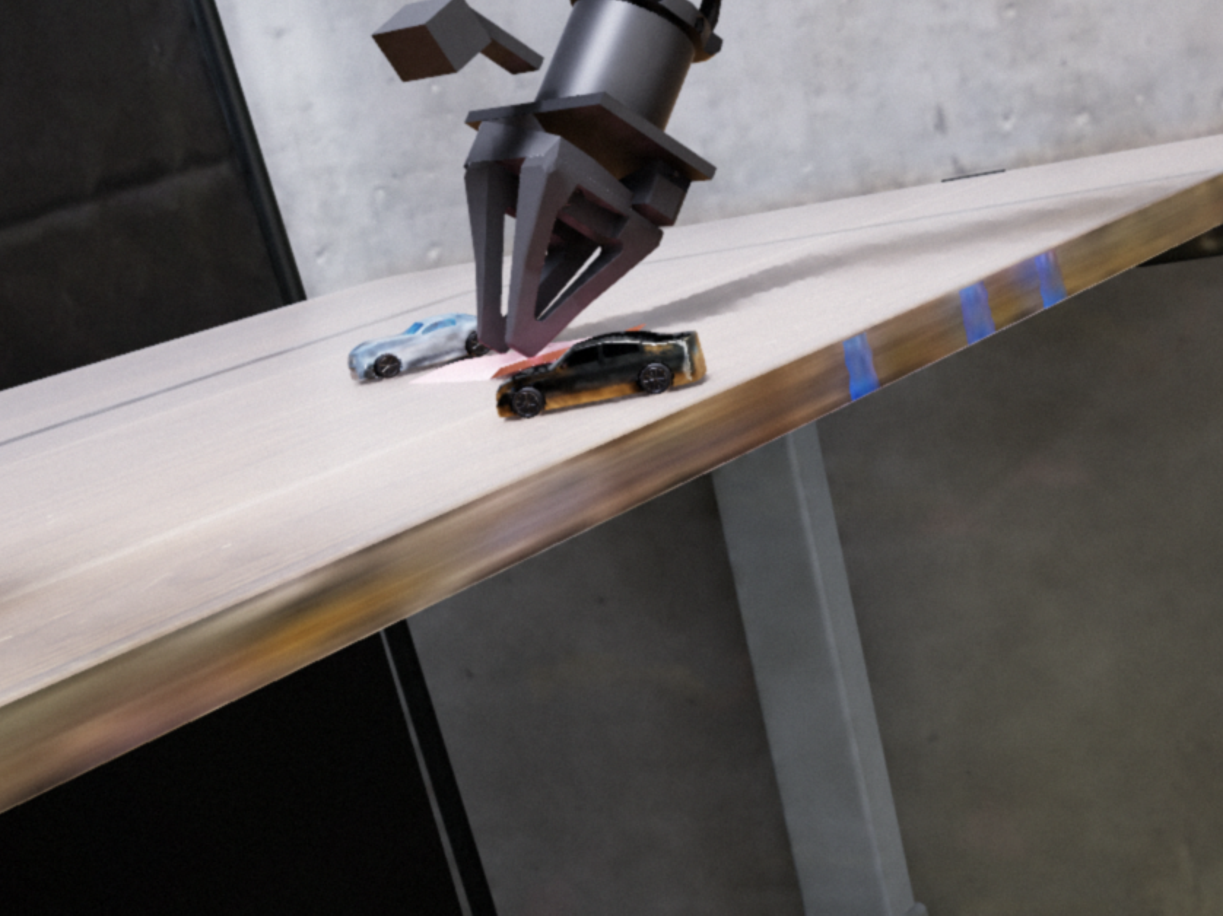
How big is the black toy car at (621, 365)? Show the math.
Actual size ≈ 7.3 cm
Edges: (497, 389), (701, 351)
Size in the image = sqrt((701 - 497)^2 + (389 - 351)^2) = 208 px
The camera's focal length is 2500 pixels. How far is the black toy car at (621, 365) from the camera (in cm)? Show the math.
Depth = focal length * actual size / size in the image = 2500 * 7.3 / 208 = 87.7 cm
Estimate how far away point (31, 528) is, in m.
0.865
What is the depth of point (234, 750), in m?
1.718
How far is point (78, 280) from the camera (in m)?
1.644
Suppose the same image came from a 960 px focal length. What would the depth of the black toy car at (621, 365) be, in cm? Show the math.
Depth = focal length * actual size / size in the image = 960 * 7.3 / 208 = 33.7 cm
